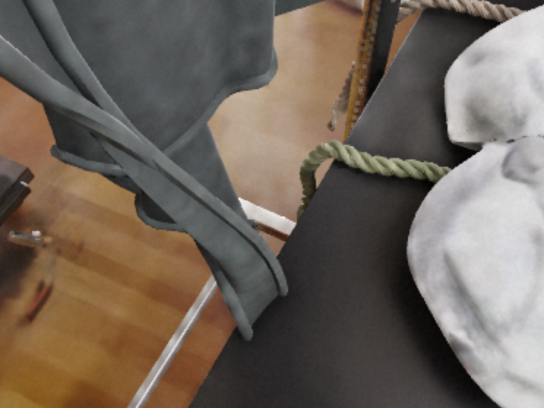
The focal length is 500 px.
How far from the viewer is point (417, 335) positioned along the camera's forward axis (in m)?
0.28

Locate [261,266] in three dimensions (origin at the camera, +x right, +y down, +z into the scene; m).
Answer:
(-0.005, 0.033, 0.252)

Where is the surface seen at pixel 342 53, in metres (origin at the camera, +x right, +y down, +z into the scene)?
(0.147, -0.301, 1.063)

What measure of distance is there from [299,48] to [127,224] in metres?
0.51

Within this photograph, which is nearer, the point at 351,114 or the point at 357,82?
the point at 357,82

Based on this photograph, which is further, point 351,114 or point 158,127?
point 351,114

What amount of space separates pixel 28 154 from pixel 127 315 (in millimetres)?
385

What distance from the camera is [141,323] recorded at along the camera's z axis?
757 mm

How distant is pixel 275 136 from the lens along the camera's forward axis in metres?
0.95

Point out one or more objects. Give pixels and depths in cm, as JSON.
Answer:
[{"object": "clothes rack", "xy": [372, 57], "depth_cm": 39.0}, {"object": "twisted cord", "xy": [328, 151], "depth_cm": 34.1}]

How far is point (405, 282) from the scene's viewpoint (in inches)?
11.62

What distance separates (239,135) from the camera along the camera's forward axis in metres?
0.95

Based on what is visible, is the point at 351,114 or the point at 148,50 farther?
the point at 351,114

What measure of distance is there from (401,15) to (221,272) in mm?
300

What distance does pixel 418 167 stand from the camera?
1.077 ft

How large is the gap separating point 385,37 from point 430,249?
17.7cm

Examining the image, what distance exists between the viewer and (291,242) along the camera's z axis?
1.026ft

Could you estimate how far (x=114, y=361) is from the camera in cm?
72.6
